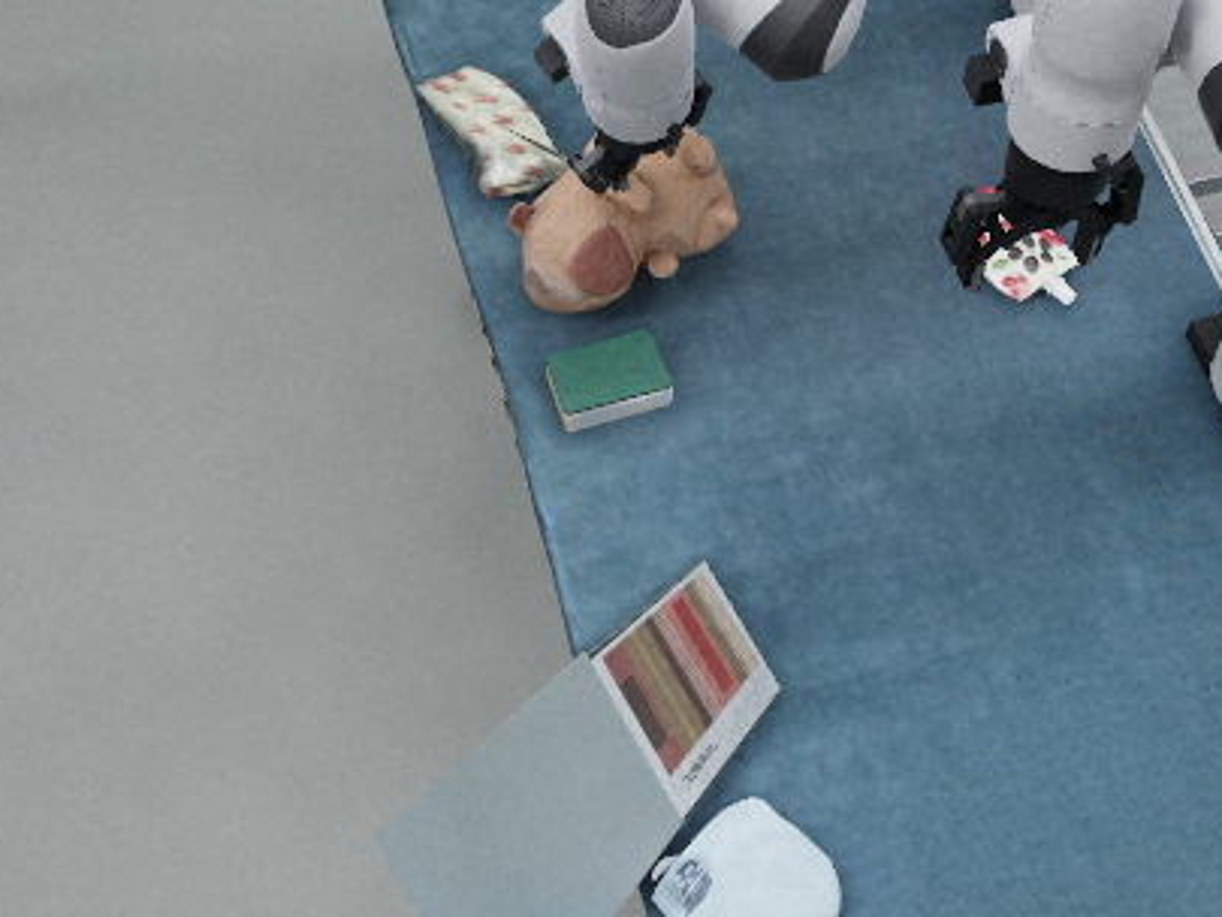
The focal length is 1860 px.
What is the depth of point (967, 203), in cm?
131.8
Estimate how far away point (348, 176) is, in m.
2.776
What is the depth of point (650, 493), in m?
1.683
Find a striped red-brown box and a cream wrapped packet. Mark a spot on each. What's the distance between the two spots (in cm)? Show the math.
Striped red-brown box: at (629, 761), depth ≈ 153.9 cm
Cream wrapped packet: at (487, 101), depth ≈ 186.7 cm
Offset across the image ≈ 65.0 cm
Depth offset = 186.7 - 153.9 = 32.8 cm
Straight-line distance = √(offset across the image² + depth offset²) = √(65.0² + 32.8²) = 72.8 cm
